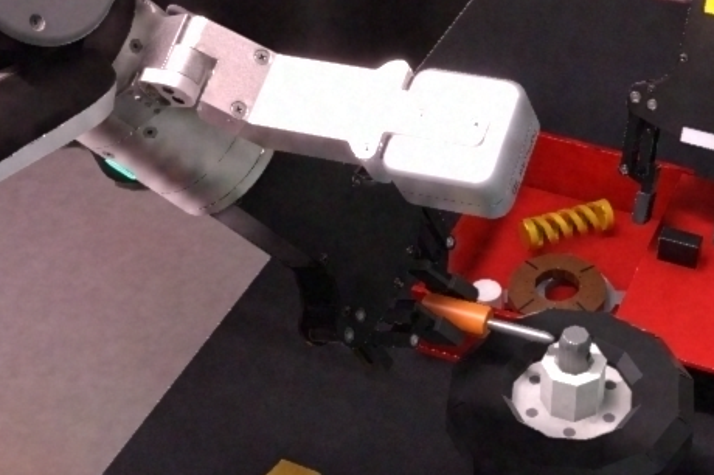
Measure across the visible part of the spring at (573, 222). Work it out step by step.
Real size ≈ 6.1 cm
Opposite edges: (520, 236), (612, 213)
Apparent size = √((612 - 520)² + (236 - 213)²) = 95 px
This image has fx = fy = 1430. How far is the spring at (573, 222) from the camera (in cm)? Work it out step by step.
Depth = focal length × real size / apparent size = 1430 × 6.1 / 95 = 91.8 cm
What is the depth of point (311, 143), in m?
0.491
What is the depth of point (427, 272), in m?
0.645
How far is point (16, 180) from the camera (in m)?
2.066
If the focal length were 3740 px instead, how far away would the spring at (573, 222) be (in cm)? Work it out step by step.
Depth = focal length × real size / apparent size = 3740 × 6.1 / 95 = 240.1 cm
